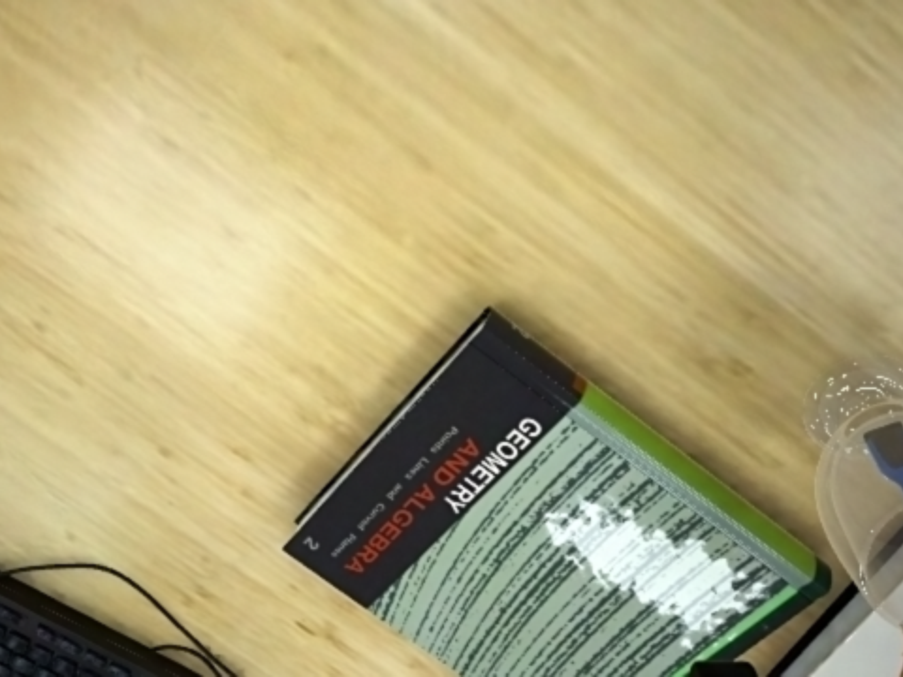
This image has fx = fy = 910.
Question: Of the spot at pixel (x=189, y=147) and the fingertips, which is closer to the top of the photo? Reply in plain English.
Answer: The spot at pixel (x=189, y=147) is nearer the top of the photo than the fingertips.

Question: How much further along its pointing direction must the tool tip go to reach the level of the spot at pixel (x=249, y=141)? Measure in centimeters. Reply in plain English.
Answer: 39.0 centimeters or so.

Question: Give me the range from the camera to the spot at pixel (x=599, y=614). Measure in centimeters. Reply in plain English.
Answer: It's 53.4 centimeters away.

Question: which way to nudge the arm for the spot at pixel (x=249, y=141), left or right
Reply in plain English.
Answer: Left, as far as I can tell.

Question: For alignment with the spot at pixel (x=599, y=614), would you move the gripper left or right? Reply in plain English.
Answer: I'd say right.

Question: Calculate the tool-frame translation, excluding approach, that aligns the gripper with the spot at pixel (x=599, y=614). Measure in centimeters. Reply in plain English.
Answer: To line the gripper up with the spot at pixel (x=599, y=614) in its own frame, it should move 14.0 centimeters right and 29.1 centimeters down.

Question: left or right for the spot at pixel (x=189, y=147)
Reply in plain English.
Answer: I'd say left.

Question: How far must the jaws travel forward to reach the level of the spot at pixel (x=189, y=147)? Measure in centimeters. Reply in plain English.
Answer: Still 39.6 centimeters.

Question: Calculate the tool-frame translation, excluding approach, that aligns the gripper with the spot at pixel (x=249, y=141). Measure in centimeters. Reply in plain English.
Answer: The gripper should go 5.9 centimeters left and 3.4 centimeters down.

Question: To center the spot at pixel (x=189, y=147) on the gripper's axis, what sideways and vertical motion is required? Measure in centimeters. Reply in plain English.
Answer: The in-plane displacement from the gripper axis to the spot at pixel (x=189, y=147) amounts to 9.3 centimeters left and 3.9 centimeters down.

